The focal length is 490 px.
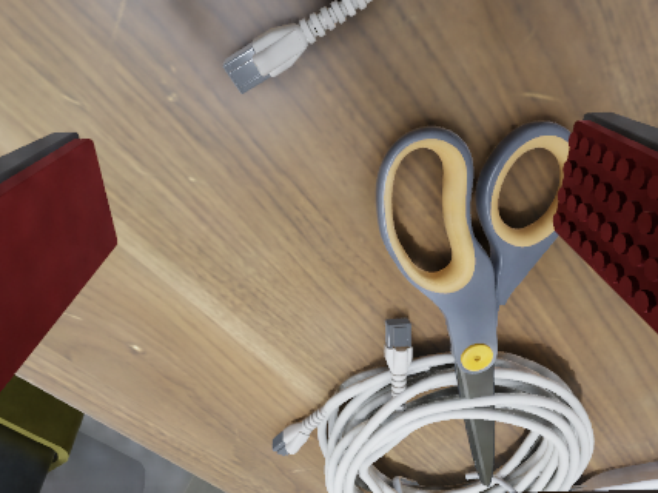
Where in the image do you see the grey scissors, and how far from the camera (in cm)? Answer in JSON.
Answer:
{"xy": [480, 301], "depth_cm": 21.6}

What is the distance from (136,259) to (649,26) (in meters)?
0.222

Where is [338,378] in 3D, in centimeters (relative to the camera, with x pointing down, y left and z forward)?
(7.5, -0.5, 28.0)

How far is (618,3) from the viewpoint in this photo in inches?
6.86

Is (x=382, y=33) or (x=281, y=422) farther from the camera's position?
(x=281, y=422)

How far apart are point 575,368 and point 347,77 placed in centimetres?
22.0

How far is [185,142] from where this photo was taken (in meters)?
0.190

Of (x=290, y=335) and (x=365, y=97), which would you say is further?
(x=290, y=335)

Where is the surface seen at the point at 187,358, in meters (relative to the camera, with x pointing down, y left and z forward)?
(0.060, 0.076, 0.261)

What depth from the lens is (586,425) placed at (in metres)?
0.276

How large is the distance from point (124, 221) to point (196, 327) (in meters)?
0.069

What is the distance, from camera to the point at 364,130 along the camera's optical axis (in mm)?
194

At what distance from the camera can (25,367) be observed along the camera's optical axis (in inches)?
10.07

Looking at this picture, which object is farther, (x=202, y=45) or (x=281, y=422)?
(x=281, y=422)

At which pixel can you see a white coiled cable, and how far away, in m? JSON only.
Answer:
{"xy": [392, 421], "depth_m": 0.250}

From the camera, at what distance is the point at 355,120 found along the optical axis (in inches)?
7.52

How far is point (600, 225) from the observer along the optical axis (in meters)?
0.080

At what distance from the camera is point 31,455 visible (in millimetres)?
384
